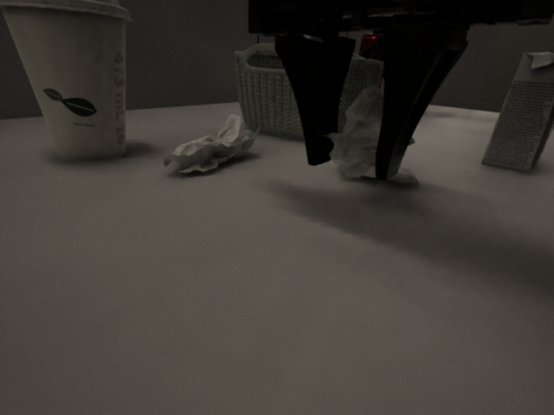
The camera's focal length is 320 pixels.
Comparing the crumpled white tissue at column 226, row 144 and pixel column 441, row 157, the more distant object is pixel column 441, row 157.
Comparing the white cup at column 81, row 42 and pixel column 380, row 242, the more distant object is the white cup at column 81, row 42.
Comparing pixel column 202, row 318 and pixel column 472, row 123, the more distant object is pixel column 472, row 123.
